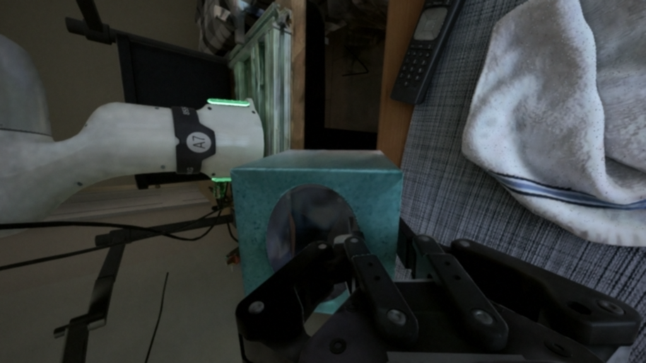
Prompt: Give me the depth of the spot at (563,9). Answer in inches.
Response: 6.8in.

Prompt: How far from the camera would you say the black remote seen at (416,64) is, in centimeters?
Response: Looks like 28.5cm.

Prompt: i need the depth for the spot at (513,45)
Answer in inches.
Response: The depth is 8.3in.

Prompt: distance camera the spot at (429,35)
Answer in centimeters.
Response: I'd say 26.9cm.

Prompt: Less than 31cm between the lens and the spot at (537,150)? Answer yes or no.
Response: yes

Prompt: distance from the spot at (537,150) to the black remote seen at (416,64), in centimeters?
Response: Roughly 17.2cm.

